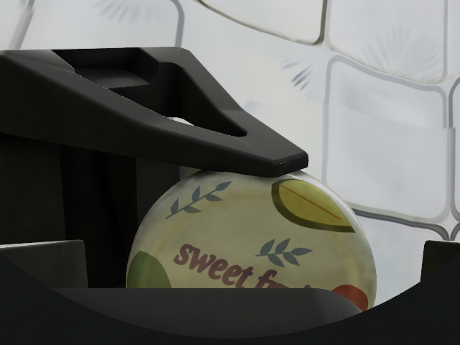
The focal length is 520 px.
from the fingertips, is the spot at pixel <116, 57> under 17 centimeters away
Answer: Yes.
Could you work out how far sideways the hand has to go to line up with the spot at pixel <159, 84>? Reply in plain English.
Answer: 3 centimeters left, more or less.
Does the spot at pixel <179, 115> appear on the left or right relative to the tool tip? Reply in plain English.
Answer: That's left.
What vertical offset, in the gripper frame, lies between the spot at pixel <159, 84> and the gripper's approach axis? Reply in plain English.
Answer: Should be 4 centimeters up.
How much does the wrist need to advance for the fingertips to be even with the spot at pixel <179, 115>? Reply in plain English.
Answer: 5 centimeters more.
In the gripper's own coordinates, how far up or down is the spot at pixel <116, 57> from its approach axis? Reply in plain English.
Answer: Move 5 centimeters up.
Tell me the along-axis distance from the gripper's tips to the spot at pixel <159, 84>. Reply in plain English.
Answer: It's 4 centimeters.
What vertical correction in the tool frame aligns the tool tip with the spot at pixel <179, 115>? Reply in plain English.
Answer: I'd say 3 centimeters up.
